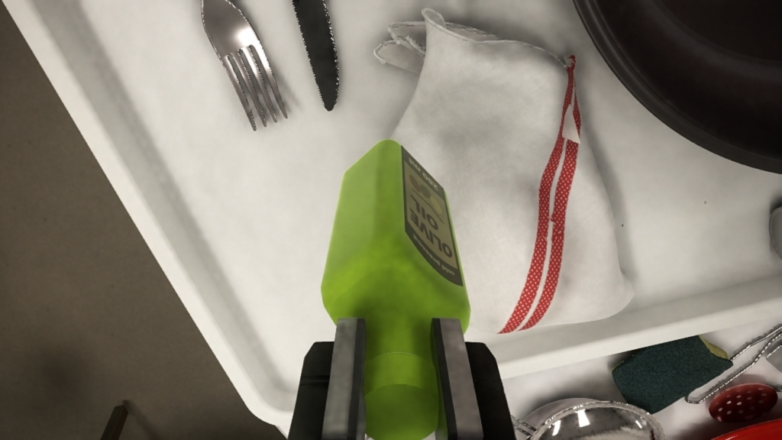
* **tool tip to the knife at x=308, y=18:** 197 mm
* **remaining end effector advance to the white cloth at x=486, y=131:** 146 mm
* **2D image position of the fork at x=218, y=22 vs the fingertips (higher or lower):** Higher
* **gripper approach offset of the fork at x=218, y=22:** 184 mm
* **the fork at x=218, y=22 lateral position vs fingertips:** Left by 89 mm
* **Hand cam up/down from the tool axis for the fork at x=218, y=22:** Up
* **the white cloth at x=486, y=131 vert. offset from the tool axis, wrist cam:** Up by 8 mm
